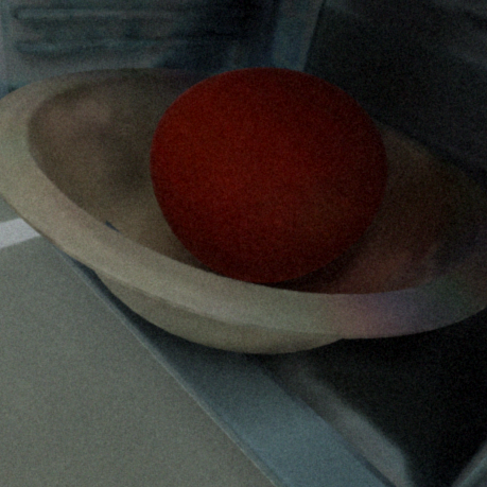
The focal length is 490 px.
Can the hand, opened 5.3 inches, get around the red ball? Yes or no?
yes

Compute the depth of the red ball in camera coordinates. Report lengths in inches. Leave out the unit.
5.2

